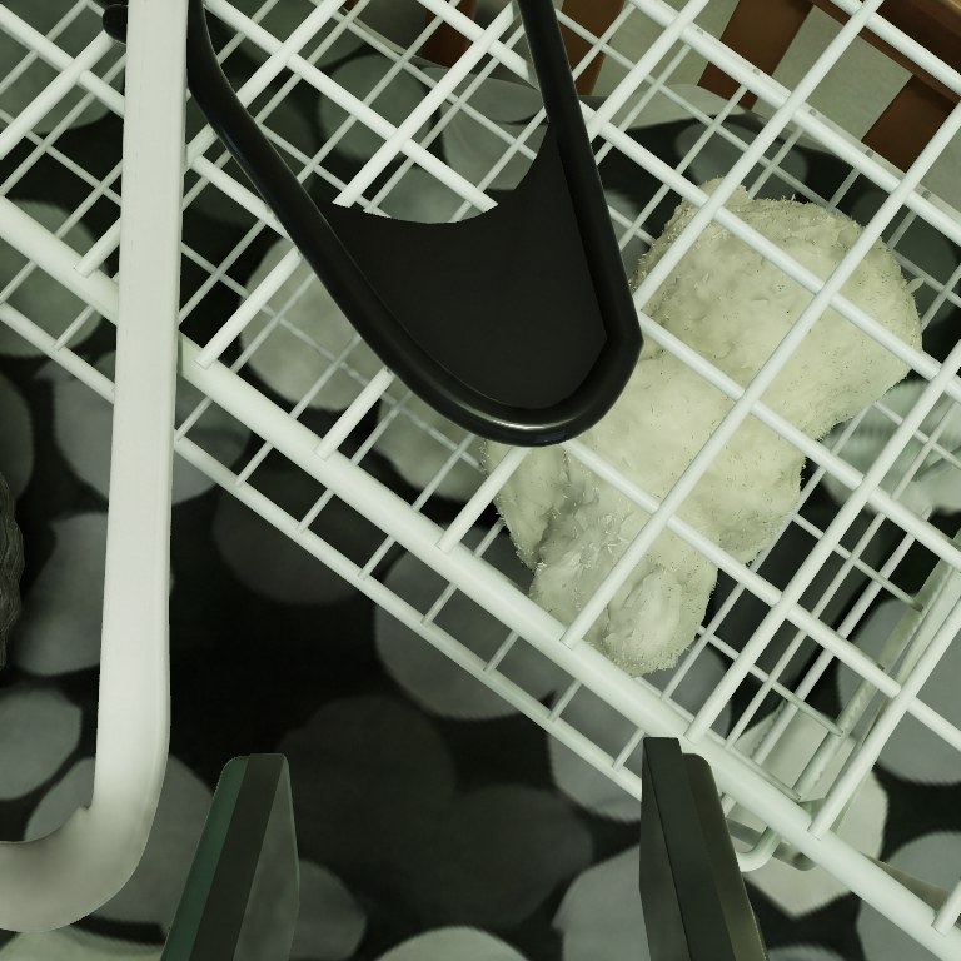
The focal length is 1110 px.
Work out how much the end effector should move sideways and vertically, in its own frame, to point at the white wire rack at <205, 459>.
Left: 94 mm; down: 77 mm.
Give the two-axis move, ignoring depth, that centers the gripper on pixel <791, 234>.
Right: 93 mm; up: 7 mm.
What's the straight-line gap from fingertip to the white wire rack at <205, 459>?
Approximately 283 mm.
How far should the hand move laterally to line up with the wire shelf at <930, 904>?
Right: 106 mm.
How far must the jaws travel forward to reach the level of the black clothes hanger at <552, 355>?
Approximately 90 mm.
